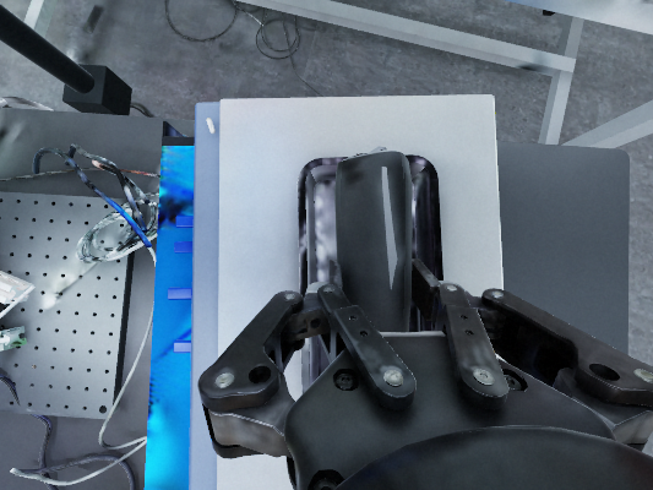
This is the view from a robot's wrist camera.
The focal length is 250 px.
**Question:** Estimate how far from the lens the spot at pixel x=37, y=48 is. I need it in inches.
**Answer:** around 11.9 inches

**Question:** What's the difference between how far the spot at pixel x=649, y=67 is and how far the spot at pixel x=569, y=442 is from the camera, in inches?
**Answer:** around 44.5 inches

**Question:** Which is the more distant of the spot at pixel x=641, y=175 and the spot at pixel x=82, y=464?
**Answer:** the spot at pixel x=641, y=175

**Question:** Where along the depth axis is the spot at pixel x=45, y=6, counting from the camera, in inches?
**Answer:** around 38.5 inches

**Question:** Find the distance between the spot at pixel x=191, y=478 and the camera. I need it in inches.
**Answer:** around 9.2 inches

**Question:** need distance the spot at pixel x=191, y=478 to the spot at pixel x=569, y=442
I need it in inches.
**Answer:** around 12.4 inches

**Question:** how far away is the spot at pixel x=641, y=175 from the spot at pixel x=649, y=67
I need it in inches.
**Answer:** around 19.8 inches

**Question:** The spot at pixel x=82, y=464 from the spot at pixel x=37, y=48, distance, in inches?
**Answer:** around 21.5 inches

